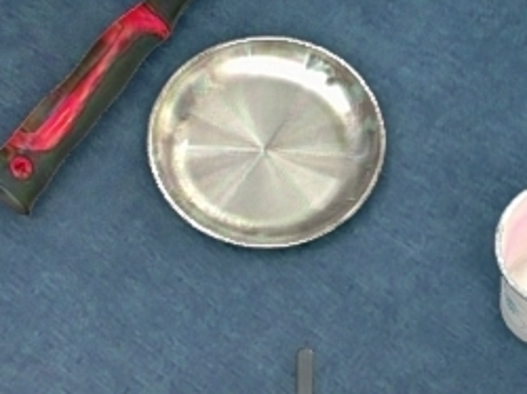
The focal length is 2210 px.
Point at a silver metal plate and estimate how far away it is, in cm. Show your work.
Position in the image: (310, 121)
Edge pixels: (147, 142), (385, 142)
Size in pixels = 385 - 147 = 238 px
True size ≈ 13.9 cm
Distance from the camera = focal length × true size / size in pixels = 2210 × 13.9 / 238 = 129.1 cm
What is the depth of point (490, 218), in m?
1.279
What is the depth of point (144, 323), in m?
1.267
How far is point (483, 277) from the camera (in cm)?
126.6
